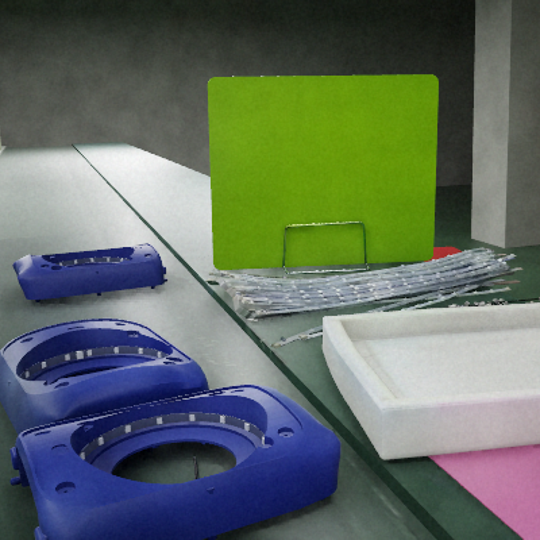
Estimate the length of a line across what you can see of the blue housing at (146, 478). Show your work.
Actual size ≈ 21.5 cm
Edge pixels: (35, 502), (337, 438)
Apparent size = sqrt((337 - 35)^2 + (502 - 438)^2) = 309 px
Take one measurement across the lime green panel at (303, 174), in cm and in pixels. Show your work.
Actual size ≈ 39.2 cm
Edge pixels: (210, 175), (436, 173)
Apparent size = sqrt((436 - 210)^2 + (175 - 173)^2) = 226 px
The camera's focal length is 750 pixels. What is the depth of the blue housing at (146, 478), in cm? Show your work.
Depth = focal length * actual size / apparent size = 750 * 21.5 / 309 = 52.2 cm
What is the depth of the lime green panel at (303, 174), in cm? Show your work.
Depth = focal length * actual size / apparent size = 750 * 39.2 / 226 = 130.1 cm
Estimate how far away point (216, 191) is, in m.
1.276
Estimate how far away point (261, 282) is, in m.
1.049
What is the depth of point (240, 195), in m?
1.283
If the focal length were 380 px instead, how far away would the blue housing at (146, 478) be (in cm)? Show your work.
Depth = focal length * actual size / apparent size = 380 * 21.5 / 309 = 26.4 cm
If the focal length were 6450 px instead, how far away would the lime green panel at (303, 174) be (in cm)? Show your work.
Depth = focal length * actual size / apparent size = 6450 * 39.2 / 226 = 1118.8 cm
